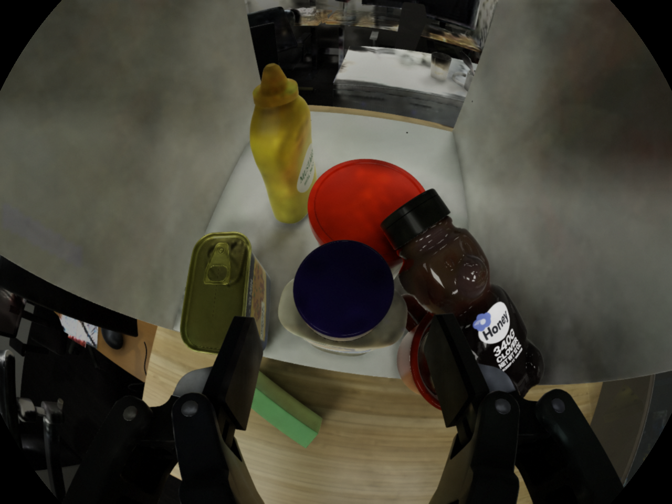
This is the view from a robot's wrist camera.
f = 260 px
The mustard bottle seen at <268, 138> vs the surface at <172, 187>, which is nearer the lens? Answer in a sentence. Checking the mustard bottle seen at <268, 138> against the surface at <172, 187>, the one with less depth is the mustard bottle seen at <268, 138>.
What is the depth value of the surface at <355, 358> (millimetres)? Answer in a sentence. The surface at <355, 358> lies at roughly 239 mm from the camera.
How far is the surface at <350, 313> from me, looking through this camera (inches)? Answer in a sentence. The surface at <350, 313> appears at a camera distance of 3.7 in.
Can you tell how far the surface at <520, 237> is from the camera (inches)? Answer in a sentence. From the lens, the surface at <520, 237> is about 7.3 in away.
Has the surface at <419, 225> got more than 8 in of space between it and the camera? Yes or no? No
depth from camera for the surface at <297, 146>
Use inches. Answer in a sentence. Measured from the camera, the surface at <297, 146> is 8.3 in away.
